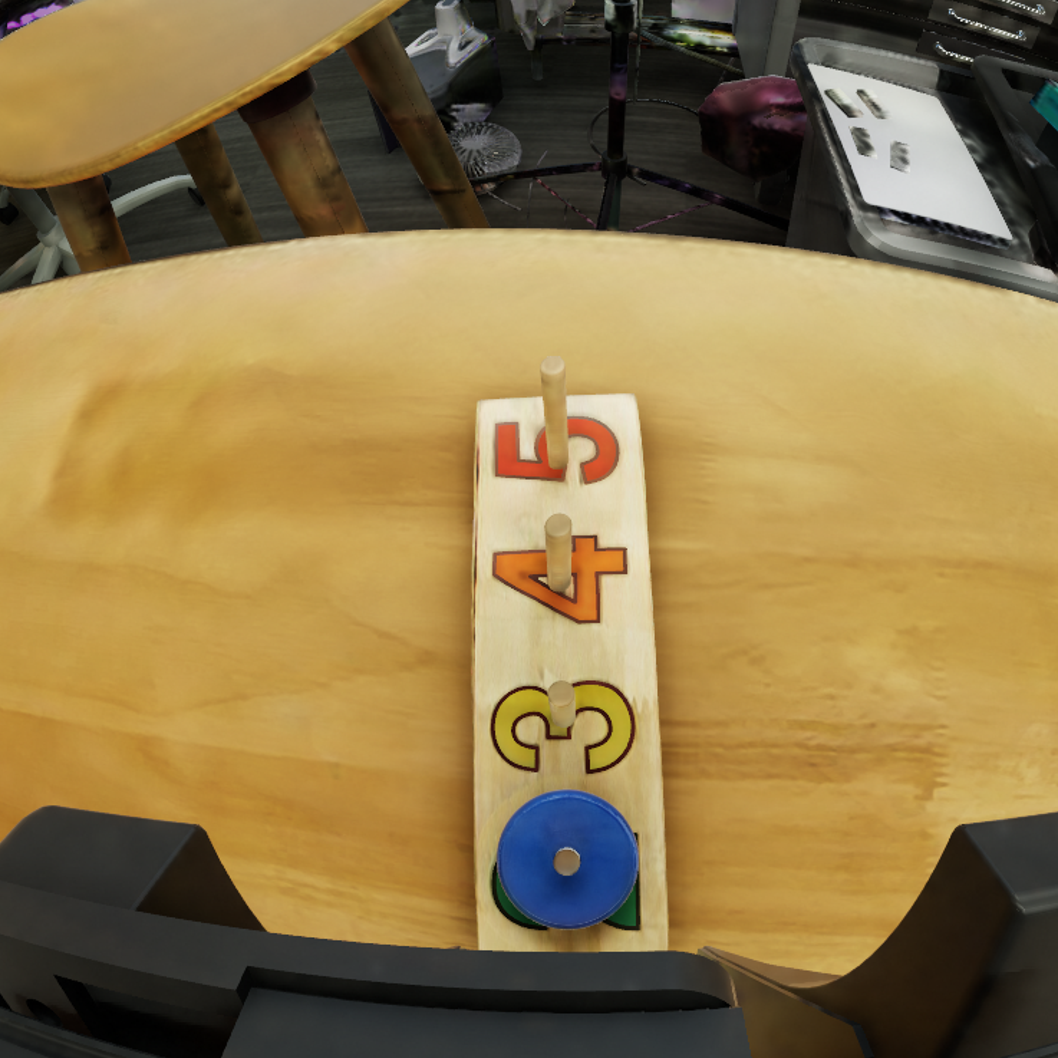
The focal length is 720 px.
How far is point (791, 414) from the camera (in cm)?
24.5
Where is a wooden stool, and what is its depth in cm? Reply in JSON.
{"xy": [128, 79], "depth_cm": 30.8}
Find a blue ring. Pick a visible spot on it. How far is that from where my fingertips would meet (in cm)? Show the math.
Where the fingertips would meet: at (582, 964), depth: about 14.8 cm
Blue ring: at (549, 817), depth: about 18.7 cm
Ahead = object depth - fingertip depth = 18.7 - 14.8 = 3.9 cm
Right of the fingertips: about -0.8 cm
Down from the fingertips: about -2.4 cm
Total distance = sqrt(ahead^2 + right^2 + down^2) = sqrt(3.9^2 + (-0.8)^2 + (-2.4)^2) = 4.6 cm
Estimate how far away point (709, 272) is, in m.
0.265
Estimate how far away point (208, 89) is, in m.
0.275
